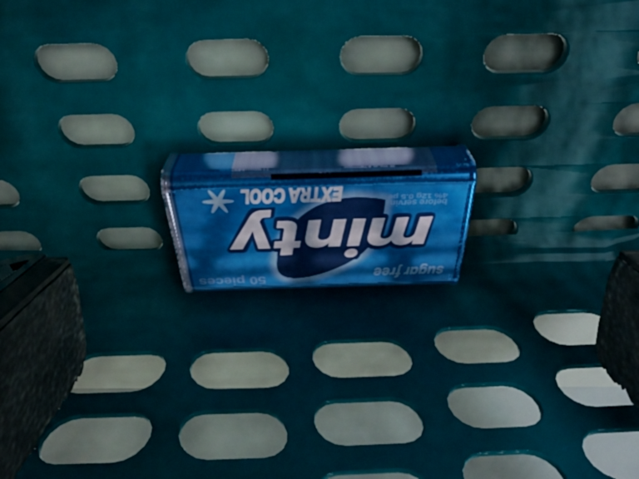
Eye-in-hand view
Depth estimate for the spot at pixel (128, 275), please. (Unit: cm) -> 15.9 centimetres
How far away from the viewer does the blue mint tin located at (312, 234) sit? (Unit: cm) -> 13.5 centimetres
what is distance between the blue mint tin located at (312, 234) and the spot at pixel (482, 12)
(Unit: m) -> 0.067 metres
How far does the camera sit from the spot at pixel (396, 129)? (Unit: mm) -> 139 millimetres
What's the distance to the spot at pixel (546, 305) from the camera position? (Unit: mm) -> 151 millimetres
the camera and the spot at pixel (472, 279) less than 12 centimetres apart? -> no
